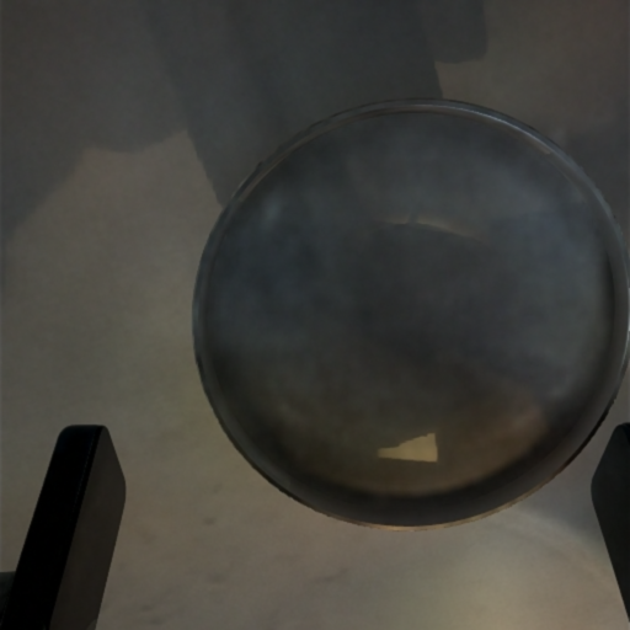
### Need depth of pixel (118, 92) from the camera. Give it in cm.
The depth is 22.2 cm.

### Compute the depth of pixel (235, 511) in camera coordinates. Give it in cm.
I'd say 25.2 cm.

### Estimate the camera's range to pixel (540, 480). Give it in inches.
I'd say 5.1 in.

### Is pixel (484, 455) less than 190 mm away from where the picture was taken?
yes

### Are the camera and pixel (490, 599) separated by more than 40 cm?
no

